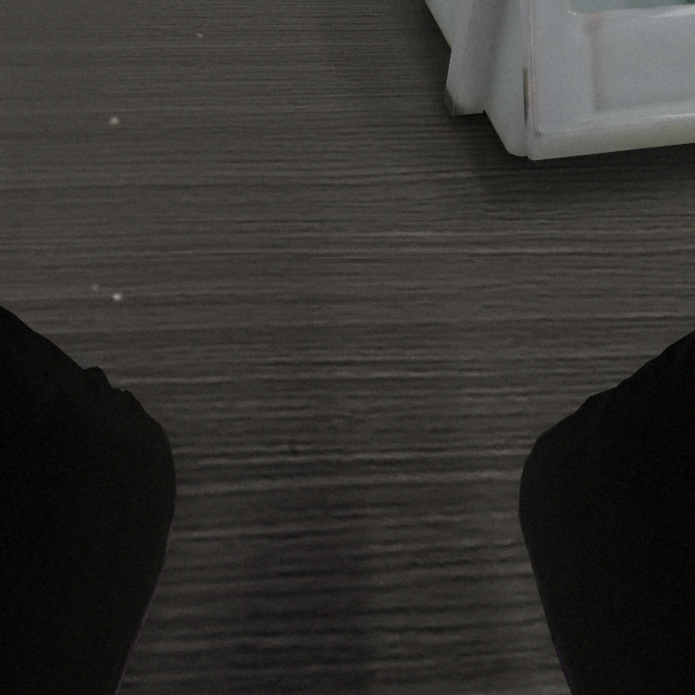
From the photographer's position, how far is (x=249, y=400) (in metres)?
0.166

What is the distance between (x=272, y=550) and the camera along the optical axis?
0.476 ft

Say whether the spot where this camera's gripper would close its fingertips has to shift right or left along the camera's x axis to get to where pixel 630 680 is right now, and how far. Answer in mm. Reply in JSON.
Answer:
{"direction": "right", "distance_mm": 25}

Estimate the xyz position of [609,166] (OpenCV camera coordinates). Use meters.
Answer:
(0.078, -0.054, 0.223)

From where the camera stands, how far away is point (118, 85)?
23.7 centimetres

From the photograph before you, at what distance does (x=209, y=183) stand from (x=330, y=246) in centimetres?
4.2

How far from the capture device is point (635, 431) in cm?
6.3

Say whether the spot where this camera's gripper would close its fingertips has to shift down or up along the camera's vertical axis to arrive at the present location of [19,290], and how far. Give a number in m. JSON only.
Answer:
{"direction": "up", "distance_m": 0.024}

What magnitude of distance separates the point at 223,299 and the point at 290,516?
0.060 m

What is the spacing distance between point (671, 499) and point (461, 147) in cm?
18.4

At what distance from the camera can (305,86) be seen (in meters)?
0.241

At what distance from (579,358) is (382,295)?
0.050 metres

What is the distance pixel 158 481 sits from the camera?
3.58 inches

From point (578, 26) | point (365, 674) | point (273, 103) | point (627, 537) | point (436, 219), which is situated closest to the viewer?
point (627, 537)

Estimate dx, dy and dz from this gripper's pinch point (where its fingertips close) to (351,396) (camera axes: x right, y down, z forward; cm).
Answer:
(0.1, 0.1, 6.9)

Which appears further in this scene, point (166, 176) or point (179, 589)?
point (166, 176)

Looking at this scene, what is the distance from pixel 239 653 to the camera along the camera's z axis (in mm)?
133

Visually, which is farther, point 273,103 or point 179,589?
point 273,103

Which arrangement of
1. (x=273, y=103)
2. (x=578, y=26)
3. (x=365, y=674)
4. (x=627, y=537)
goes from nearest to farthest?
(x=627, y=537)
(x=365, y=674)
(x=578, y=26)
(x=273, y=103)

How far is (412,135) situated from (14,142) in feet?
0.386

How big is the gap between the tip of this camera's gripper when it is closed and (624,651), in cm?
4.5

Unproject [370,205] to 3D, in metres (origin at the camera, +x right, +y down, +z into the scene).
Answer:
(0.006, -0.039, 0.207)

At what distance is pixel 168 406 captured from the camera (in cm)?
16.4

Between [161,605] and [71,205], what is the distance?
0.379 feet

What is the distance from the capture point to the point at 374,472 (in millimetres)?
156

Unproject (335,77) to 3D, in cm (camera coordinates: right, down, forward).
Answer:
(-0.4, -8.9, 24.5)

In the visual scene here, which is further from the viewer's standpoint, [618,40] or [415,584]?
[618,40]
